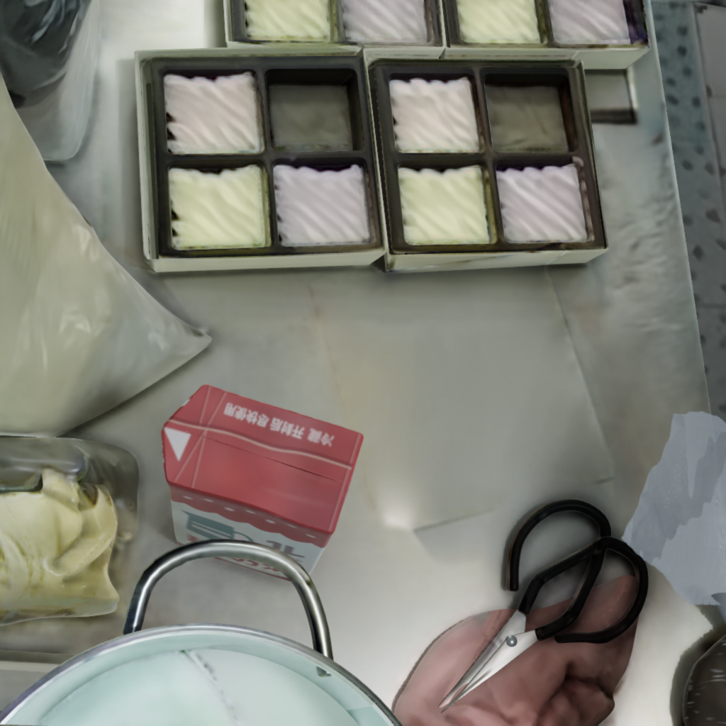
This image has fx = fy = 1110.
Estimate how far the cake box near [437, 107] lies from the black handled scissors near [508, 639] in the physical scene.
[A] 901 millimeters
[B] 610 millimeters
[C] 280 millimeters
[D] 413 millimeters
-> [D]
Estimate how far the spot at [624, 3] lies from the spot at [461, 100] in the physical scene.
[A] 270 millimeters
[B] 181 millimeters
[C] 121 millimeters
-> [B]
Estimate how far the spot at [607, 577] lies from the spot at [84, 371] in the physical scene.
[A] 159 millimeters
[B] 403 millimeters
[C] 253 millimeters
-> [B]
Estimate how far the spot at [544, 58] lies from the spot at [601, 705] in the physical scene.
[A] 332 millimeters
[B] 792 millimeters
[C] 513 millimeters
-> [C]
